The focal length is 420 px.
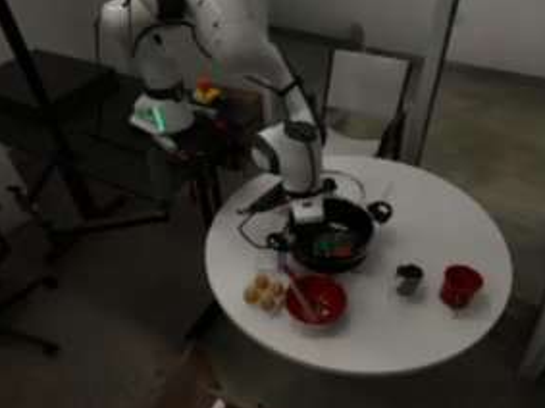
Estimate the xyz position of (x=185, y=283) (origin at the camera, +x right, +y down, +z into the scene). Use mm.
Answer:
(-446, 411, 2082)

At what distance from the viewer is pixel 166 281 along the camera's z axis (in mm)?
2096

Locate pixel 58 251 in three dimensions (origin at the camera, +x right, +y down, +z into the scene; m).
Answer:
(-1.140, 0.257, 2.176)

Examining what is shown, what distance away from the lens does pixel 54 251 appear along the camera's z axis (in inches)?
85.70

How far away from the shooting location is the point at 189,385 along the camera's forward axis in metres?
0.837

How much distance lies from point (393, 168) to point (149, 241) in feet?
4.601

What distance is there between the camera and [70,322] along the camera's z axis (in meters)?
1.920

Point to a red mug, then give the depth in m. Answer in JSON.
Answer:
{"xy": [451, 289], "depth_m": 1.065}

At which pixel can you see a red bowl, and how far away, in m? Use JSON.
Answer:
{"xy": [320, 287], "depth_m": 1.135}

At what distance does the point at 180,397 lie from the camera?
814mm

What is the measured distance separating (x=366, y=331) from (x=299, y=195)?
419 millimetres

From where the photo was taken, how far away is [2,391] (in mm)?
1656

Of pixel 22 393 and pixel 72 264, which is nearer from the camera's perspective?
pixel 22 393

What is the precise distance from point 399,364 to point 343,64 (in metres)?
1.770

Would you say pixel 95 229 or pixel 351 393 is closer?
pixel 95 229

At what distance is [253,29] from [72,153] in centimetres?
78.2

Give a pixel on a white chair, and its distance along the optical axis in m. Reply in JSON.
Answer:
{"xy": [376, 77], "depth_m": 2.310}

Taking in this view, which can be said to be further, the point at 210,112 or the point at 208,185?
the point at 210,112

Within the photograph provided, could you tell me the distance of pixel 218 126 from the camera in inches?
57.53

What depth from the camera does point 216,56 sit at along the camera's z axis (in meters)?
0.899
